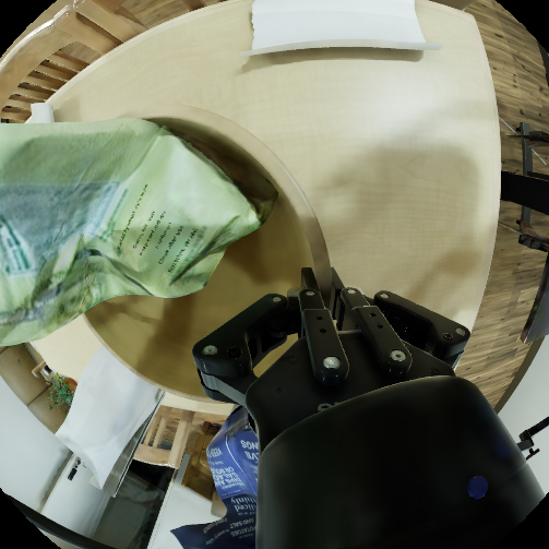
[INFO] the chair at x=166, y=455 vs the green bag at x=74, y=205 farther: The chair.
[INFO] the point at x=215, y=154 vs the point at x=91, y=136 farther: The point at x=215, y=154.
[INFO] the point at x=500, y=236 vs the point at x=158, y=28 farther: The point at x=500, y=236.
[INFO] the point at x=78, y=376 vs the point at x=105, y=286 farther: The point at x=78, y=376.
[INFO] the point at x=542, y=310 camera range: 26.0 cm.
[INFO] Euclidean the point at x=78, y=376–the chair at x=166, y=455: 38.7 cm.
